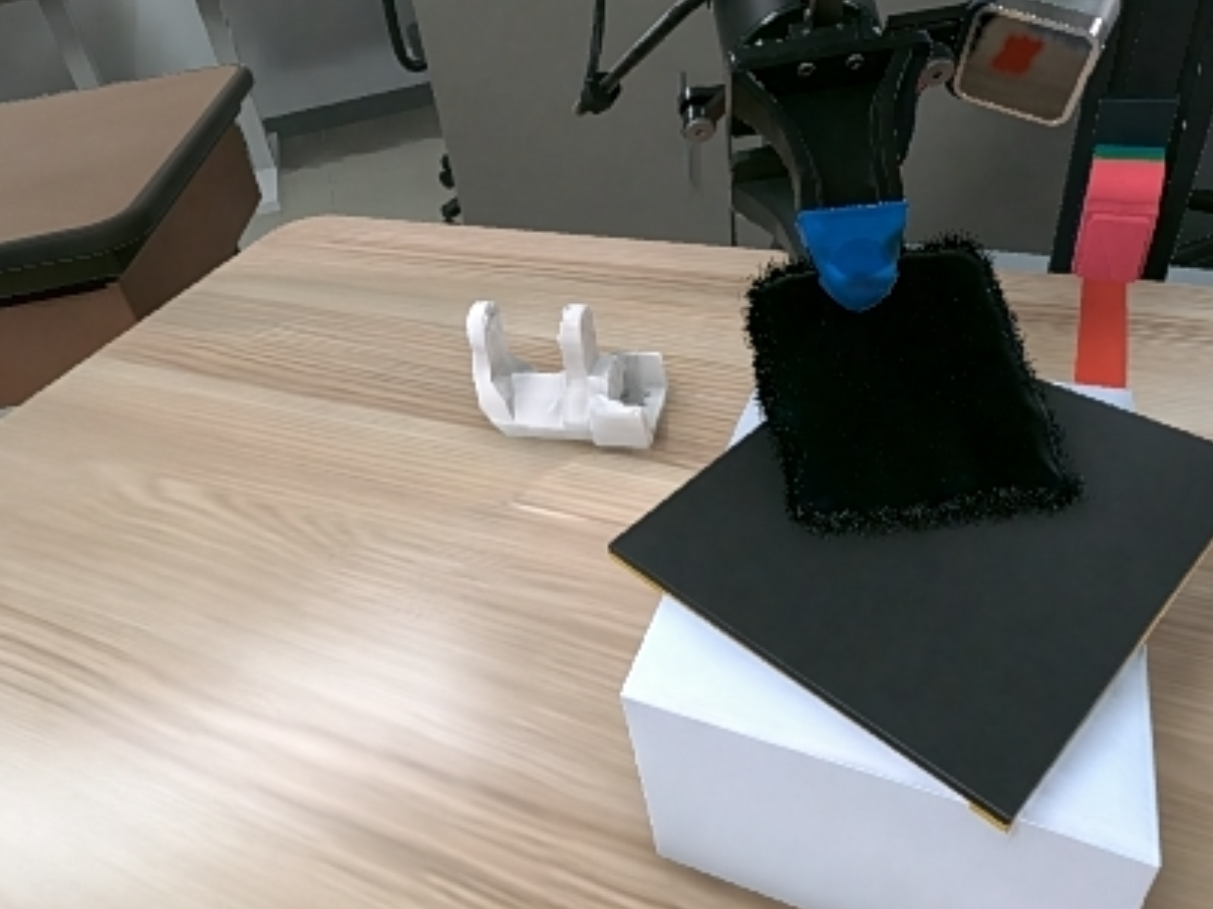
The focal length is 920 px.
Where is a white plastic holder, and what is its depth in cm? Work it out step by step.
Location: (636, 386)
Endpoints: (473, 365), (668, 381)
Apparent size = sqrt((668 - 473)^2 + (381 - 365)^2) = 196 px
True size ≈ 9.3 cm
Distance = focal length * true size / apparent size = 920 * 9.3 / 196 = 43.7 cm
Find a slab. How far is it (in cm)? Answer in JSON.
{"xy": [970, 666], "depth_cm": 20.7}
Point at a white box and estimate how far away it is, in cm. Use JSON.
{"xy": [817, 808], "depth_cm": 21.2}
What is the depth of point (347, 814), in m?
0.291
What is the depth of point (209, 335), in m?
0.564
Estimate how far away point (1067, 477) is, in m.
0.242
